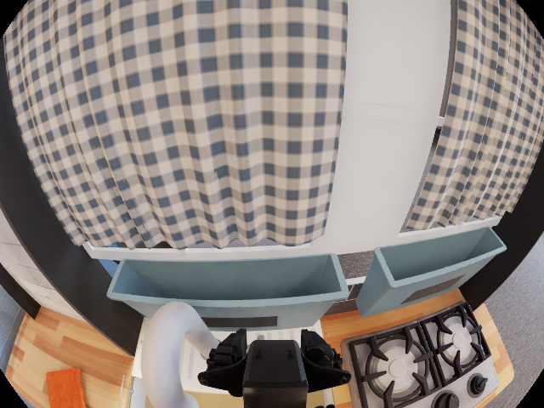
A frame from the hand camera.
At what distance from the camera does the tap spout at [174, 316] appear?
(A) 7 centimeters (B) 13 centimeters
B
please estimate depth for the surface at [104, 87]
(A) 10 centimeters (B) 6 centimeters
A
What's the camera's distance to the surface at [490, 134]?
(A) 28 centimeters (B) 19 centimeters (C) 13 centimeters
C
If I'm looking through this camera, how far away is the surface at [481, 309]?
(A) 28 centimeters (B) 18 centimeters (C) 42 centimeters
A
